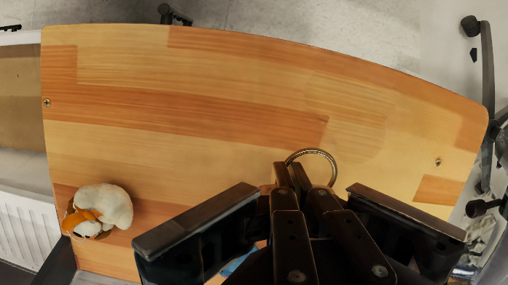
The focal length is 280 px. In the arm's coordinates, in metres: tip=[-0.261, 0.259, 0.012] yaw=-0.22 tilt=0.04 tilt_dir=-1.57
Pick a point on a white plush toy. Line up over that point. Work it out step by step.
White plush toy: pixel (109, 213)
Going straight down, the gripper lands at: (277, 151)
Offset right in the image ≈ -0.124 m
Offset up in the image ≈ -0.040 m
Image right, in the arm's axes = (cos(yaw), sin(yaw)) = (cos(-0.22), sin(-0.22)) = (0.976, -0.218)
Image up, in the arm's axes = (-sin(yaw), cos(yaw)) = (0.218, 0.976)
Move = offset right × image right + offset up × image up = -0.124 × (0.976, -0.218) + (-0.040) × (0.218, 0.976) = (-0.130, -0.012) m
New position = tip + move = (-0.261, 0.259) + (-0.130, -0.012) = (-0.391, 0.247) m
Length of the move = √((-0.130)² + (-0.012)²) = 0.131 m
Lined up already (within 0.02 m)? 0.131 ≥ 0.02, so no
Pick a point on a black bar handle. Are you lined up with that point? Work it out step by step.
Black bar handle: pixel (165, 8)
Going straight down, the gripper lands at: (277, 151)
Offset right in the image ≈ -0.113 m
Offset up in the image ≈ 0.120 m
Image right, in the arm's axes = (cos(yaw), sin(yaw)) = (cos(-0.22), sin(-0.22)) = (0.976, -0.218)
Image up, in the arm's axes = (-sin(yaw), cos(yaw)) = (0.218, 0.976)
Move = offset right × image right + offset up × image up = -0.113 × (0.976, -0.218) + 0.120 × (0.218, 0.976) = (-0.084, 0.142) m
New position = tip + move = (-0.261, 0.259) + (-0.084, 0.142) = (-0.345, 0.401) m
Length of the move = √((-0.084)² + 0.142²) = 0.165 m
Lined up (within 0.02 m)? 0.165 ≥ 0.02, so no
